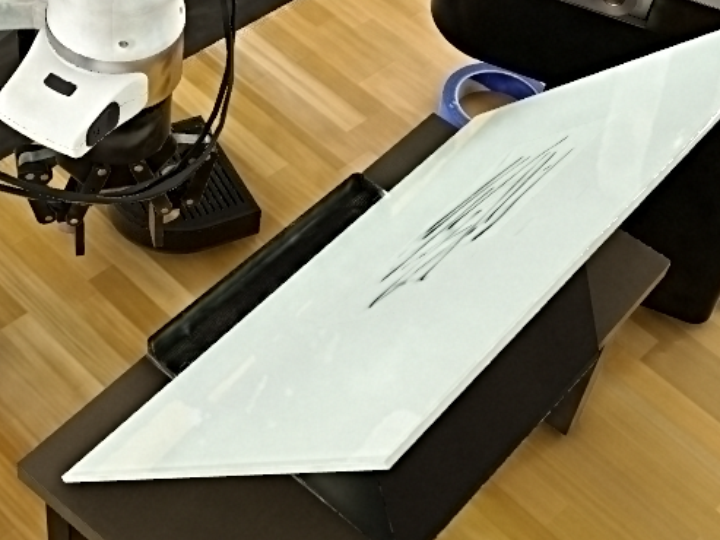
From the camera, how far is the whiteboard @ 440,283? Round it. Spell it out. sixty-eight centimetres
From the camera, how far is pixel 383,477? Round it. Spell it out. seventy-three centimetres
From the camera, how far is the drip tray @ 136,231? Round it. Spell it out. one hundred twelve centimetres
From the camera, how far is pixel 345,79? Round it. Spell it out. one hundred twenty-nine centimetres
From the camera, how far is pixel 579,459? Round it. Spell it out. one hundred six centimetres
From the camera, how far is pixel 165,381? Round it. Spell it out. eighty-two centimetres
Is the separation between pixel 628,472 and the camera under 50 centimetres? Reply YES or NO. NO
